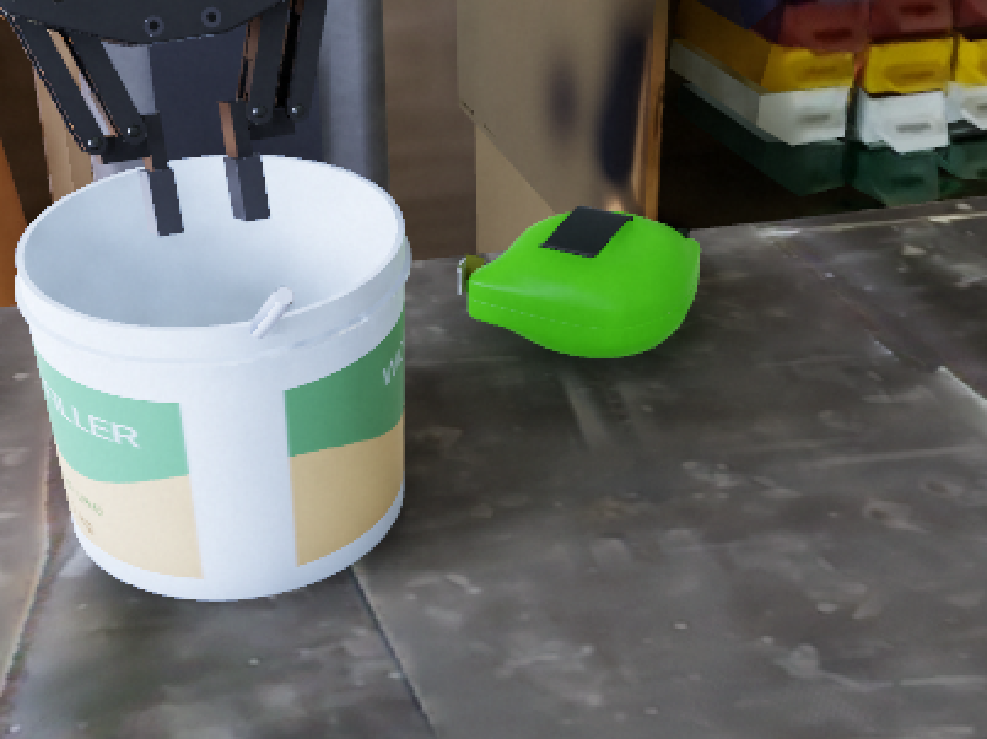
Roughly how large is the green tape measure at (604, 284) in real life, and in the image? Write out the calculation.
Real span ≈ 8.2 cm
Endpoints: (461, 262), (694, 298)
Apparent span = √((694 - 461)² + (298 - 262)²) = 236 px
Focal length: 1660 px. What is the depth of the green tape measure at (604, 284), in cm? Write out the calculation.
Distance from the camera = focal length · real span / apparent span = 1660 · 8.2 / 236 = 57.7 cm
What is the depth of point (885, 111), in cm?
142.1
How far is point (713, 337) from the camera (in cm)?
57.7
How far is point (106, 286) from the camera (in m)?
0.510
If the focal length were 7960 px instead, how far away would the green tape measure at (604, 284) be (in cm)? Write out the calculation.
Distance from the camera = focal length · real span / apparent span = 7960 · 8.2 / 236 = 276.6 cm
